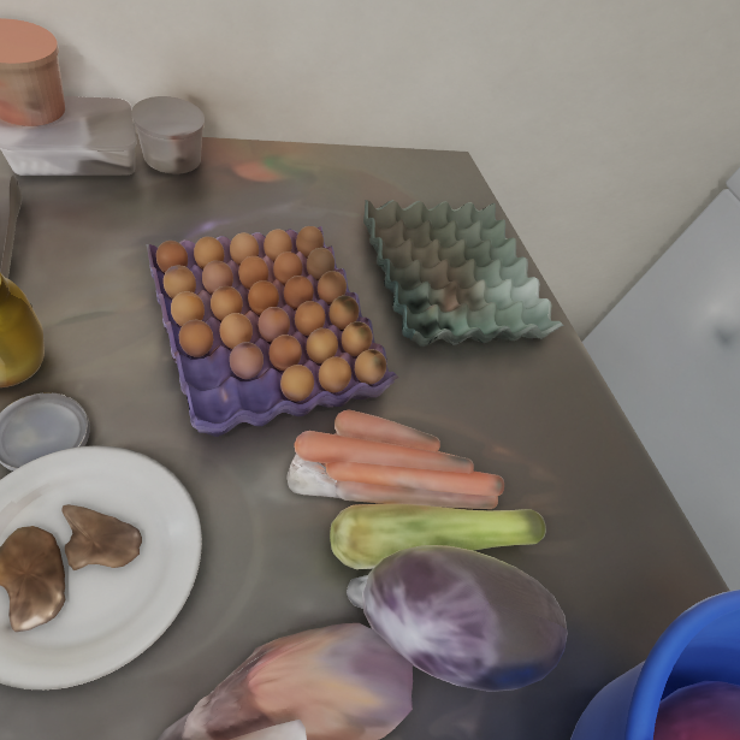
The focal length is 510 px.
The breadth of the wrapped purple vegetable located at (436, 628) is about 121 millimeters.
The longest measurement of the wrapped purple vegetable located at (436, 628) is around 199 millimeters.
Between the green zucchini and the wrapped purple vegetable located at (436, 628), the lens is nearest to the wrapped purple vegetable.
